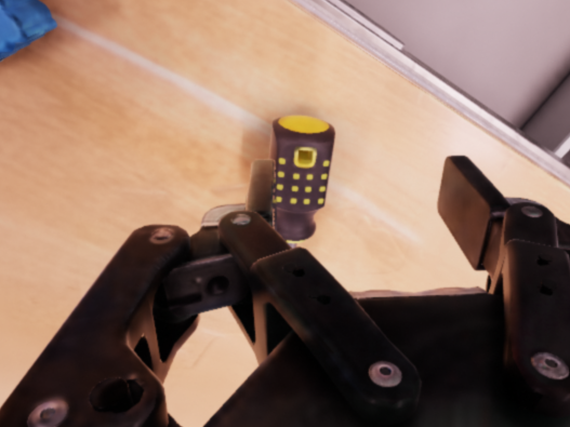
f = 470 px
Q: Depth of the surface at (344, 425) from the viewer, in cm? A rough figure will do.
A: 7 centimetres.
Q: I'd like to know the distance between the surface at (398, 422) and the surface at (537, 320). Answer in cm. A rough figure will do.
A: 3 centimetres.
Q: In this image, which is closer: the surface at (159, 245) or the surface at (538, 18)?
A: The surface at (159, 245).
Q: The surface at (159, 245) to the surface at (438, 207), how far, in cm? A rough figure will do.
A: 10 centimetres.
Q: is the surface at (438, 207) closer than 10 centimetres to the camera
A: No.
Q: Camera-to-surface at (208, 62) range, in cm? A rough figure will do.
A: 21 centimetres.
